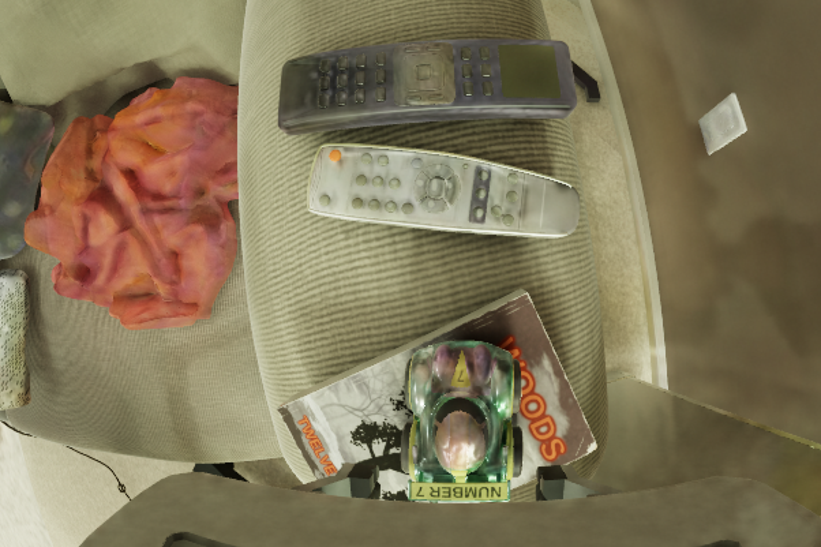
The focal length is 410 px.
**Planning a pinch grasp: is the grey remote control located at 409,191 narrower than the 4 inches finger gap?
a. Yes
b. No**
a

**How big is the grey remote control located at 409,191 along its longest side?
a. 23.2 inches
b. 12.4 inches
c. 6.6 inches
d. 43.4 inches**
c

**What depth would a depth sensor at the camera report for the small green car located at 450,430?
a. 7.0 inches
b. 2.5 inches
c. 4.2 inches
d. 1.5 inches**
a

